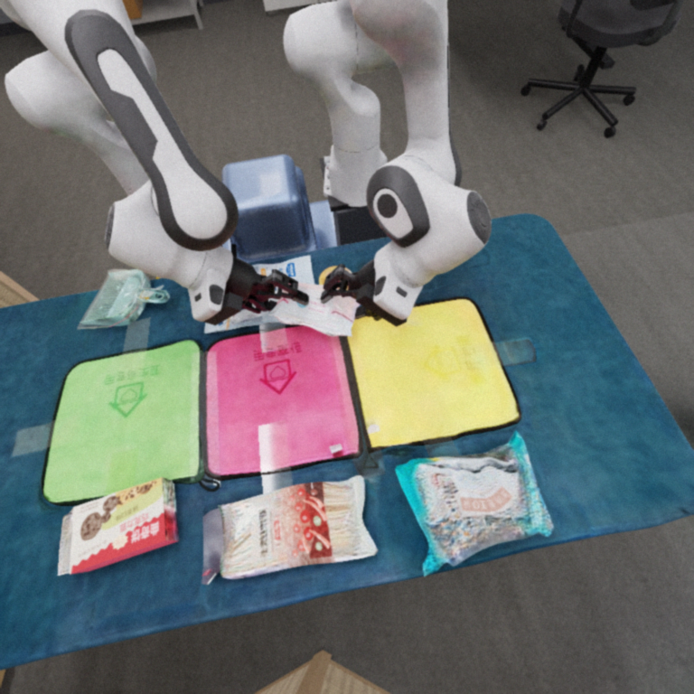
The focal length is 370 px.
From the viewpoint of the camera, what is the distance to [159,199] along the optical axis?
0.46m

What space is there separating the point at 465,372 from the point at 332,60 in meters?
0.63

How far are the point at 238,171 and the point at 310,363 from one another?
62.4 centimetres

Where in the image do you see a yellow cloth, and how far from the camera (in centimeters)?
(442, 360), 74.3 centimeters

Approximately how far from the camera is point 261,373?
0.75m

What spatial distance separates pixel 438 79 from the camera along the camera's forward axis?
494mm

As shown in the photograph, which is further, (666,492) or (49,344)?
(49,344)

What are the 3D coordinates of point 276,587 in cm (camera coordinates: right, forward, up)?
(-10.9, 58.0, -37.6)

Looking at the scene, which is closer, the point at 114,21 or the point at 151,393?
the point at 114,21

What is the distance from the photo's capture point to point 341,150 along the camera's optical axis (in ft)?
2.80

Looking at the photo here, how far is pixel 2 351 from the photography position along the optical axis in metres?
0.82

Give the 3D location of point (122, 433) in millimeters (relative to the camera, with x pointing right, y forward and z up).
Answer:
(-430, 712, -165)

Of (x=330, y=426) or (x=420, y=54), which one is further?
(x=330, y=426)

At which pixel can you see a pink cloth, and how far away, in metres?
(292, 406), 0.716 metres

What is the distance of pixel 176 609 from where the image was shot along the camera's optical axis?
57.5 cm

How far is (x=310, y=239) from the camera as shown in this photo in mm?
1107

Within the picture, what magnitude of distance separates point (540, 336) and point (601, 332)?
122mm

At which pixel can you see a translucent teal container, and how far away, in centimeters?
(126, 303), 80.2 centimeters

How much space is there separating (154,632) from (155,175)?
25.66 inches

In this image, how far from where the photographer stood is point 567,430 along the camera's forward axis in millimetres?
667

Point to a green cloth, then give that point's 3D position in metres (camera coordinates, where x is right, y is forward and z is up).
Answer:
(98, 447), at (-0.470, 0.702, -0.190)
